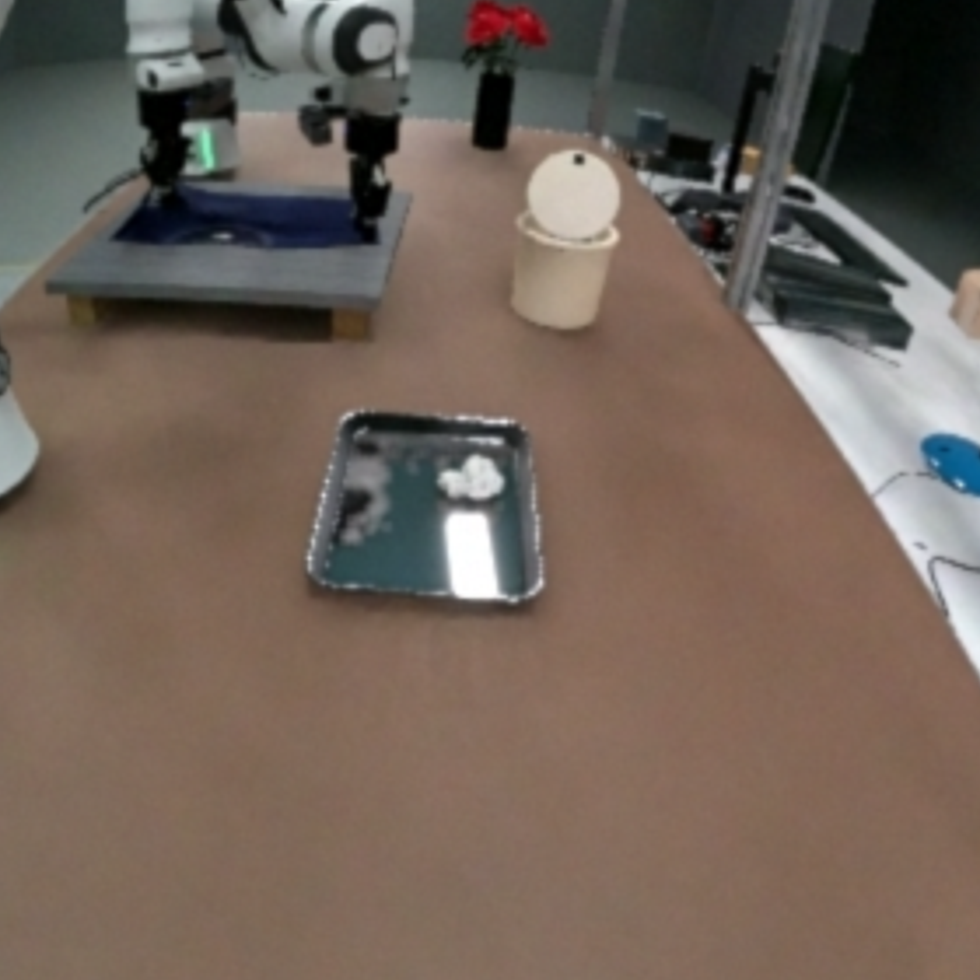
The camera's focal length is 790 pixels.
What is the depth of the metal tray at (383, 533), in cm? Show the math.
Physical size ≈ 20.5 cm
Opposite edges: (322, 499), (538, 515)
Size in the image = √((538 − 322)² + (515 − 499)²) = 217 px
Distance from the camera = focal length × physical size / size in the image = 790 × 20.5 / 217 = 74.6 cm
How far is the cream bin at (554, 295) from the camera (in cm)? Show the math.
Physical size ≈ 24.6 cm
Opposite edges: (562, 328), (570, 150)
Size in the image = √((570 − 562)² + (328 − 150)²) = 178 px
Distance from the camera = focal length × physical size / size in the image = 790 × 24.6 / 178 = 109.2 cm
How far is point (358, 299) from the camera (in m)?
0.928
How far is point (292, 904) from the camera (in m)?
0.426
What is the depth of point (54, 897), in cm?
38.6
